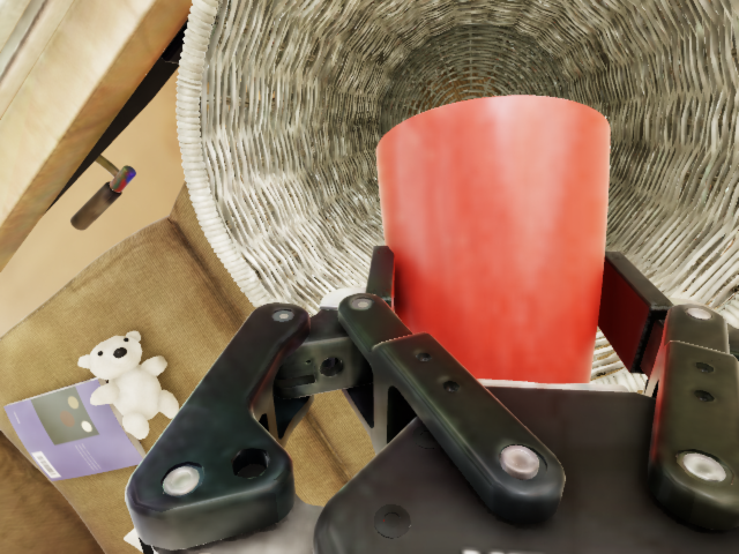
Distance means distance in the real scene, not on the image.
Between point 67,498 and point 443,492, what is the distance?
3.262 ft

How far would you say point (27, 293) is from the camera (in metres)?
1.377

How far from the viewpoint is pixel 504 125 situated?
0.413 ft

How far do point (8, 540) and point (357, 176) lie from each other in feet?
2.842

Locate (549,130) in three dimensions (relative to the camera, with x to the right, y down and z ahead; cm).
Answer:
(4.8, -3.9, 12.6)

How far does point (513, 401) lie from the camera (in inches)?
3.45

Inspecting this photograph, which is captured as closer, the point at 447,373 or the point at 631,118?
the point at 447,373

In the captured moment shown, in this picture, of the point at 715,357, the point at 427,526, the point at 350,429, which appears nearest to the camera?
the point at 427,526

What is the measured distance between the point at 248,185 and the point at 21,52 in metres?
0.144

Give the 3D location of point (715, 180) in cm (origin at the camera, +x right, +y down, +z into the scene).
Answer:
(18.2, -5.1, 24.7)

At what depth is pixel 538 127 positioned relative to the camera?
126mm

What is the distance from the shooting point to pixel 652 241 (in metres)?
0.276

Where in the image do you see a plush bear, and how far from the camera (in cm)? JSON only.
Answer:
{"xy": [122, 354], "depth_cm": 60.4}

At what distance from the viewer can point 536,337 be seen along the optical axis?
4.95 inches

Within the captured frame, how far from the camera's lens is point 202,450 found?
7.4 centimetres

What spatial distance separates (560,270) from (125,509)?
0.882m

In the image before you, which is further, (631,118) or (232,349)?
(631,118)

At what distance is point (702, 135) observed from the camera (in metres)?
0.258
